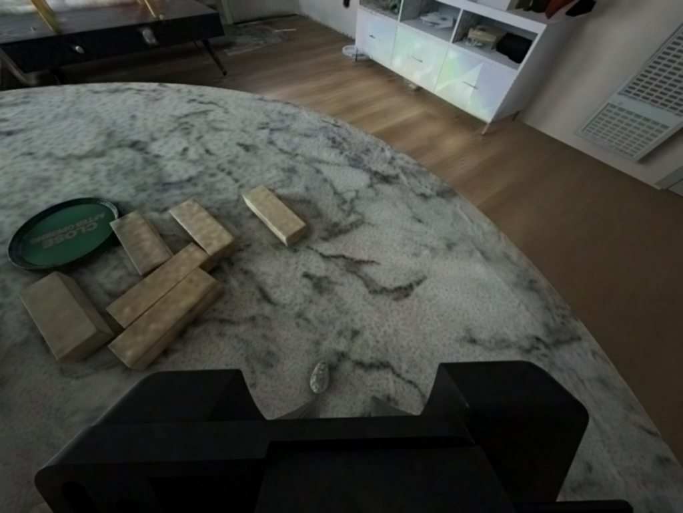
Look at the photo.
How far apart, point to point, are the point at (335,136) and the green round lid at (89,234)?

296 mm.

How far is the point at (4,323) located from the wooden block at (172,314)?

134 mm.

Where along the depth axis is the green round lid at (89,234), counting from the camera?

213 mm.

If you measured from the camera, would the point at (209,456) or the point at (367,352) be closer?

The point at (209,456).

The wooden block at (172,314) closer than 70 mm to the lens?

No.

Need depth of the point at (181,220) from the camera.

213 mm.

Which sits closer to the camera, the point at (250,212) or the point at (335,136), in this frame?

The point at (250,212).

